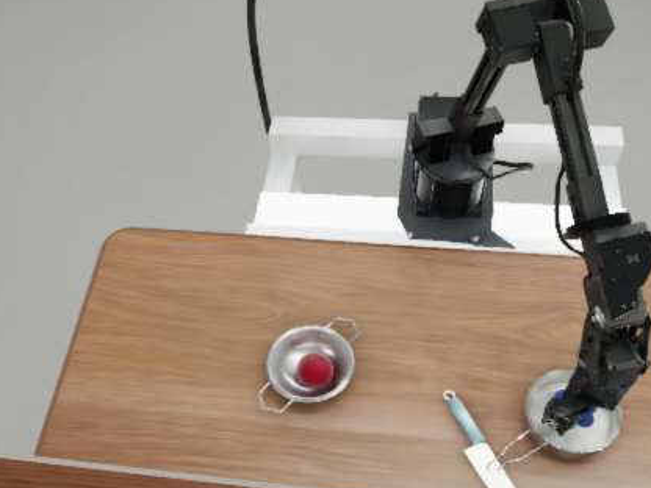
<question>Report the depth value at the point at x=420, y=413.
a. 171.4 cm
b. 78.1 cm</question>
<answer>b</answer>
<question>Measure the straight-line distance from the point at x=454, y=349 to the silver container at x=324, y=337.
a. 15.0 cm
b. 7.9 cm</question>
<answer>a</answer>
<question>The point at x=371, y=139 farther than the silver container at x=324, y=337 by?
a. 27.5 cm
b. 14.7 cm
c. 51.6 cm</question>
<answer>a</answer>
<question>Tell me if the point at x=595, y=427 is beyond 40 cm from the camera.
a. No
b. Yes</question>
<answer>b</answer>
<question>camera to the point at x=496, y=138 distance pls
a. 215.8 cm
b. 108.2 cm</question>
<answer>b</answer>
